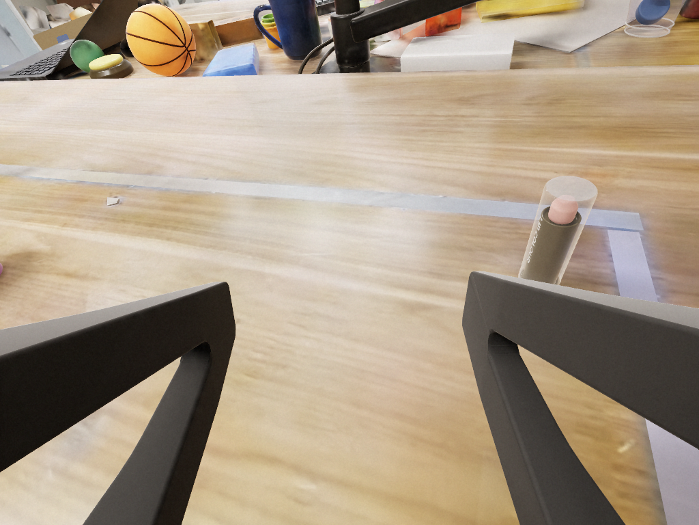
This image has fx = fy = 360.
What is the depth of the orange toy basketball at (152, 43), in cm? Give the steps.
Real span ≈ 11.7 cm
Edges: (132, 53), (189, 25)
Apparent span = √((189 - 132)² + (53 - 25)²) = 64 px
Distance = focal length × real span / apparent span = 360 × 11.7 / 64 = 65.8 cm
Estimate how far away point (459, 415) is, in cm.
16.8
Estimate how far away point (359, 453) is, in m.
0.163
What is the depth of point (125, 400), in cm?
19.8
